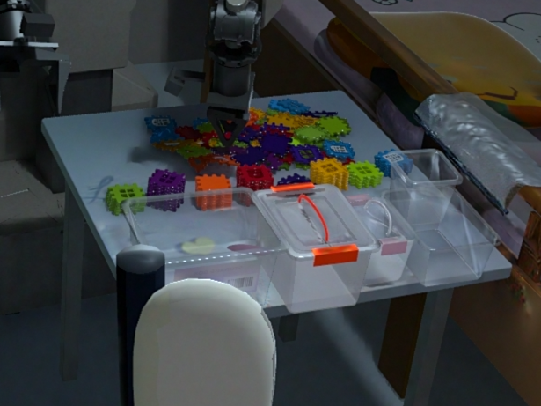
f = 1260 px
how far between the small clear container at <390, 264> and the plain dark blue tile at <270, 144>
Tell me briefly.
Looks like 40cm.

Any idea how far point <309, 112> is from the plastic wrapping at <468, 132>? Tell me briefly.
Estimated: 33cm.

dist point <241, 158> to point <62, 69>? Tell me briefly.
41cm or so.

Say the depth of the plastic wrapping at <468, 132>. Tell me briefly.
215cm or so.

Given point <374, 62> and the small clear container at <390, 264>, return the one farther from the camera. Answer in a sentence.
Point <374, 62> is the more distant one.

Is point <23, 205> less than 490cm out from the lens? Answer yes or no.
yes

Work out how far the plain dark blue tile at <270, 144> is from the camera's viewpoint. Tell me briefly.
About 217cm from the camera.

Length of the straight line joining point <23, 205> and point <82, 34>? Tell me briefly.
Approximately 37cm.

